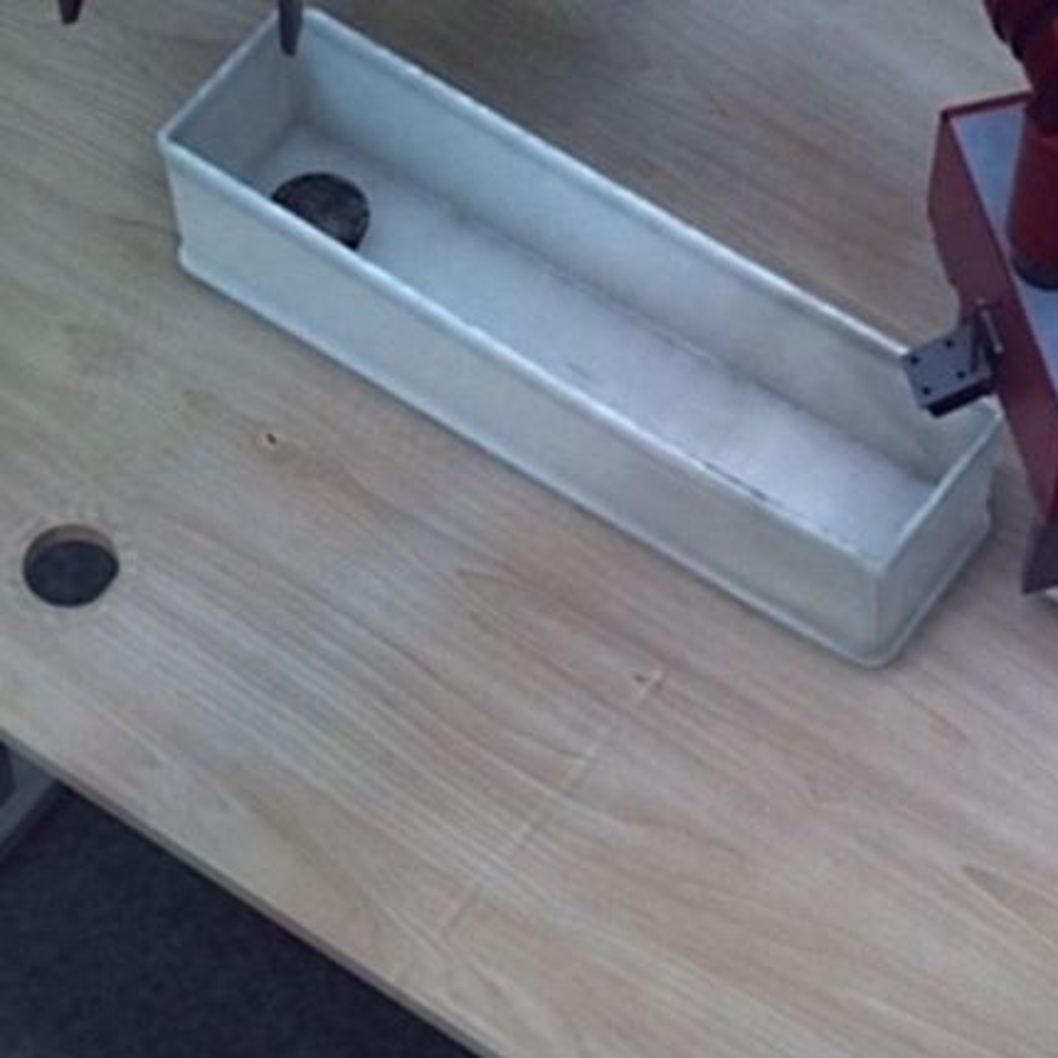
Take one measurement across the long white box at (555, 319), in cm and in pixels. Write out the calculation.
Real size ≈ 42.4 cm
Edges: (183, 106), (969, 557)
Apparent size = √((969 - 183)² + (557 - 106)²) = 906 px
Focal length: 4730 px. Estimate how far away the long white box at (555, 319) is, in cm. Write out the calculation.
Distance = focal length × real size / apparent size = 4730 × 42.4 / 906 = 221.4 cm
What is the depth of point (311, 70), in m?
2.255
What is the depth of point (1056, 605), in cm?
219.4
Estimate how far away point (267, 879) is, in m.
2.108
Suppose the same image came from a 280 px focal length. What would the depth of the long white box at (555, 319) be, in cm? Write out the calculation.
Distance = focal length × real size / apparent size = 280 × 42.4 / 906 = 13.1 cm
